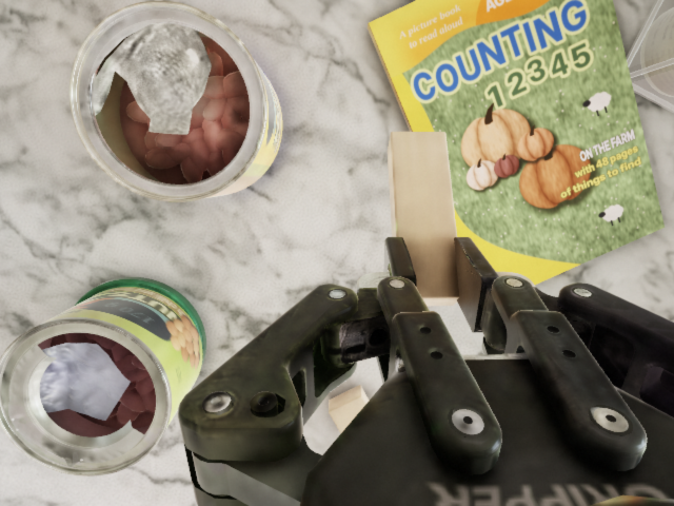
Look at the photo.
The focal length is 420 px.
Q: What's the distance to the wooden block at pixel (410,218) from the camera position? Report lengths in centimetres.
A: 16.8
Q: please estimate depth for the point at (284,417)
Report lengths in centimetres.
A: 7.8
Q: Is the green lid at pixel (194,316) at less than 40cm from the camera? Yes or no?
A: Yes
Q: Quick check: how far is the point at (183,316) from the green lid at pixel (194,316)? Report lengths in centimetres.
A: 1.1
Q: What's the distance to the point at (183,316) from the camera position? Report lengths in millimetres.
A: 261
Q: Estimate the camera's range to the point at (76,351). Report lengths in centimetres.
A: 21.7
